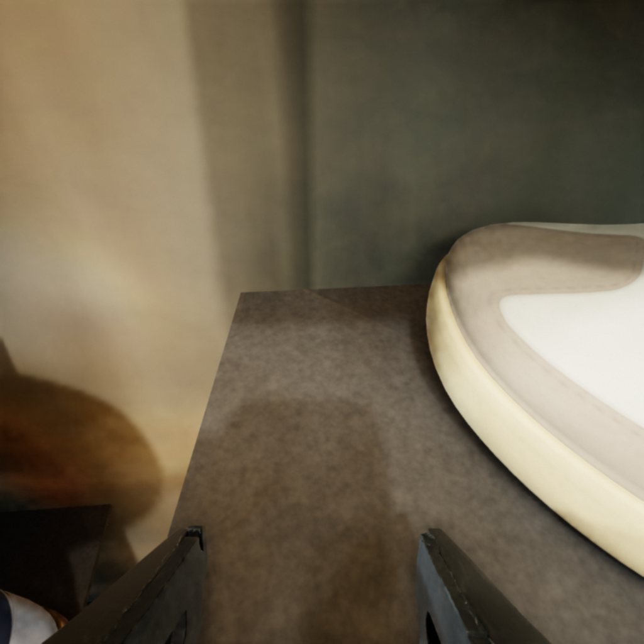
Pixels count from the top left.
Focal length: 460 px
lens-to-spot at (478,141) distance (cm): 14.6
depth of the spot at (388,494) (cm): 12.2
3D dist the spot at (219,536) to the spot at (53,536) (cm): 20.7
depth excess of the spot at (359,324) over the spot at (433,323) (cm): 3.1
